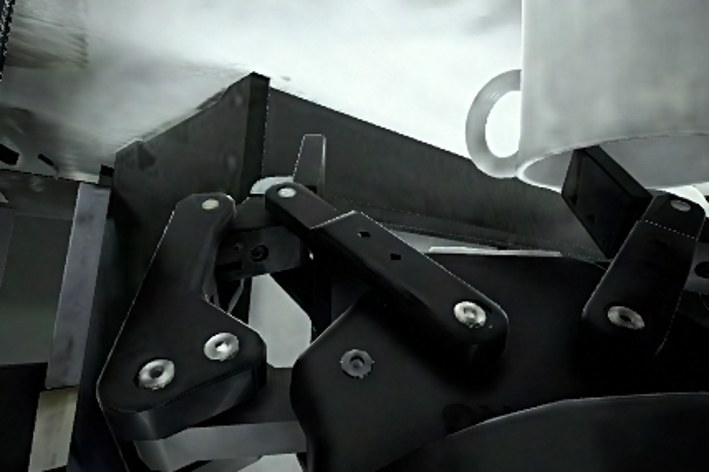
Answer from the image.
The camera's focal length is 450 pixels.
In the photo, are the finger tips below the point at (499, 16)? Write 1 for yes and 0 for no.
1

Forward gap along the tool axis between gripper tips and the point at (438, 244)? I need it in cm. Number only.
16.2

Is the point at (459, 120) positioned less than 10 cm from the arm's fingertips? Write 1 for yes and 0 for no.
0

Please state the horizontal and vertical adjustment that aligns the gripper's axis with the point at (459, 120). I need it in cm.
4.5 right / 5.3 down

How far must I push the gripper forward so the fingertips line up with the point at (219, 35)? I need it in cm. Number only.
8.4

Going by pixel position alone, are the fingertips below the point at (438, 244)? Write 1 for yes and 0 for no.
0

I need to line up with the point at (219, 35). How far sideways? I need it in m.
0.105 left

